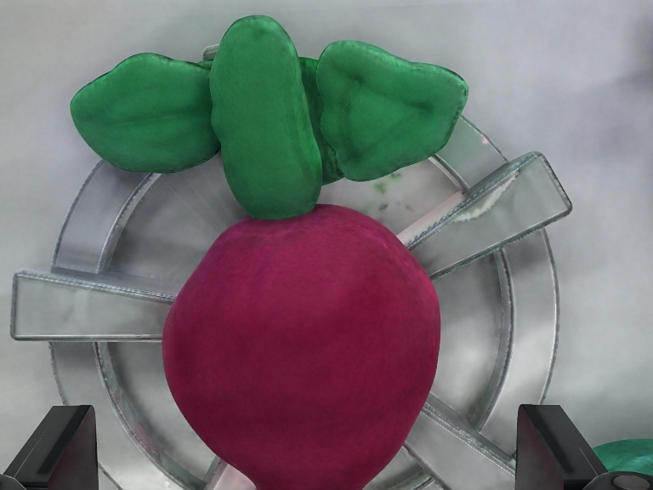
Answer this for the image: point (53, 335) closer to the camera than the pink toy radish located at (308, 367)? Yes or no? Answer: No
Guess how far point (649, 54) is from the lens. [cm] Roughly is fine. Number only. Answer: 27
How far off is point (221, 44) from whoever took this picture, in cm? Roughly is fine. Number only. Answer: 22
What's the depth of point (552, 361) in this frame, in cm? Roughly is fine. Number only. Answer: 27
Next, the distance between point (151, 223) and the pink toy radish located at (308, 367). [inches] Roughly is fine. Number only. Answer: 3
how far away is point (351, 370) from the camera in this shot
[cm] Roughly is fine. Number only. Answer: 21
